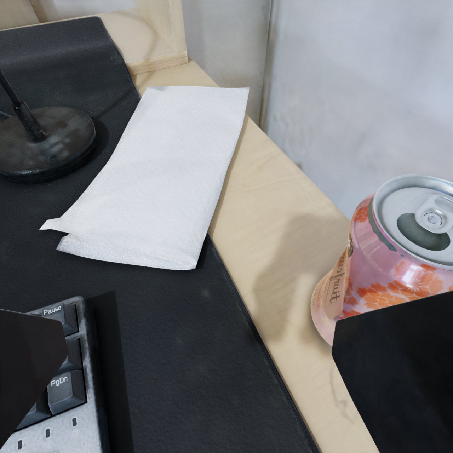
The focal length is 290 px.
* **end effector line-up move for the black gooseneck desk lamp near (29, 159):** left by 199 mm, up by 20 mm
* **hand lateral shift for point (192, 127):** left by 34 mm
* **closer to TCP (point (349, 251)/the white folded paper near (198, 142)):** point (349, 251)
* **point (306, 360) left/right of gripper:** right
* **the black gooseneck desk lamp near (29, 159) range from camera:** 309 mm
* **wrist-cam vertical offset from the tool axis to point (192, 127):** up by 51 mm
